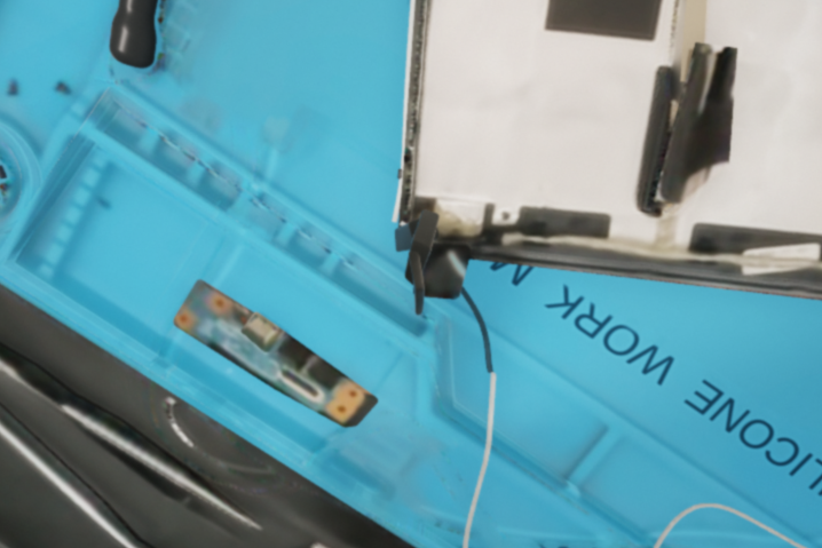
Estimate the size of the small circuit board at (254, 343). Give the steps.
Physical span ≈ 8.0 cm
Opposite edges: (185, 299), (367, 415)
Apparent span = sqrt((367 - 185)^2 + (415 - 299)^2) = 216 px
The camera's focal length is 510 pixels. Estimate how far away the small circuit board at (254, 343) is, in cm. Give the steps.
Distance = focal length * physical span / apparent span = 510 * 8.0 / 216 = 18.9 cm
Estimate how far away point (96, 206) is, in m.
0.185
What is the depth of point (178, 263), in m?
0.187
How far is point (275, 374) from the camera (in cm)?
19.1
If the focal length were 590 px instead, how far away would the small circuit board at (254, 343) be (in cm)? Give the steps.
Distance = focal length * physical span / apparent span = 590 * 8.0 / 216 = 21.9 cm
